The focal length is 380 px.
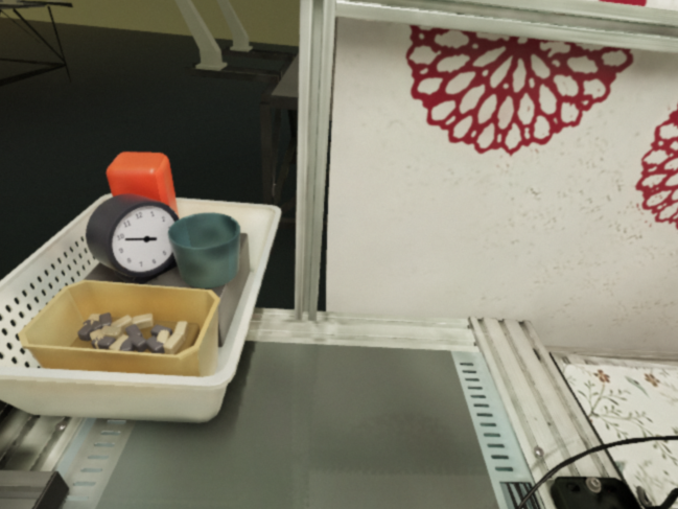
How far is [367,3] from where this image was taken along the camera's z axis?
295 mm

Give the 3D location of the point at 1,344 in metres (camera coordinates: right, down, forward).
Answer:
(-0.315, 0.083, 0.362)

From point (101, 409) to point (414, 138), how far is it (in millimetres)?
397

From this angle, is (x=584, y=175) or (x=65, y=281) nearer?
(x=584, y=175)

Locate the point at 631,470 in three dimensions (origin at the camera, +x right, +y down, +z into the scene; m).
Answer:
(0.289, 0.213, 0.372)

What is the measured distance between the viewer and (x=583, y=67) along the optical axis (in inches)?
13.55

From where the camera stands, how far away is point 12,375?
0.292 m

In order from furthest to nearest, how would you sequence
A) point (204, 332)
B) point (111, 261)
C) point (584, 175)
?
1. point (584, 175)
2. point (111, 261)
3. point (204, 332)

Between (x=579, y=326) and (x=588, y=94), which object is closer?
(x=588, y=94)

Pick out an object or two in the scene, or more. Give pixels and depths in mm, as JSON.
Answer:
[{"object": "white basket", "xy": [59, 386], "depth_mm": 316}, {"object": "small teal cup", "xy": [208, 250], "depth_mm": 391}, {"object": "dark grey clock", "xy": [137, 227], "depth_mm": 398}]

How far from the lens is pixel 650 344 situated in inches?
22.24

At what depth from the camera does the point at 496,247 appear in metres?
0.466

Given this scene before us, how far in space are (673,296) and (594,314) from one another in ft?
0.338

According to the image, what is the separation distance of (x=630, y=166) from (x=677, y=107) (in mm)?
66

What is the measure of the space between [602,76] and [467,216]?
7.22 inches

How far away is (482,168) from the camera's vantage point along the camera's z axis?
406mm

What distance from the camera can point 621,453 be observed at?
1.268 ft

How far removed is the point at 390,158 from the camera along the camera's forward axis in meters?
0.402
